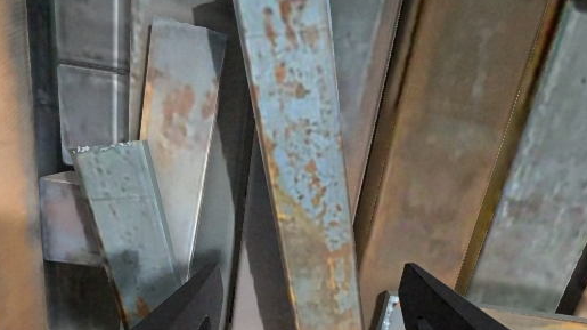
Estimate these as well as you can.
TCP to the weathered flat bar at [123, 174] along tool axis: 3 inches
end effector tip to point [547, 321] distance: 8 inches
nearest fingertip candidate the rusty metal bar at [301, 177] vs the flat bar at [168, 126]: the rusty metal bar
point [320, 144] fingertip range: 3 inches
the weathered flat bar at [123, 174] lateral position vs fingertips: 4 inches to the left
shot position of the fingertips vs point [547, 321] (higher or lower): higher
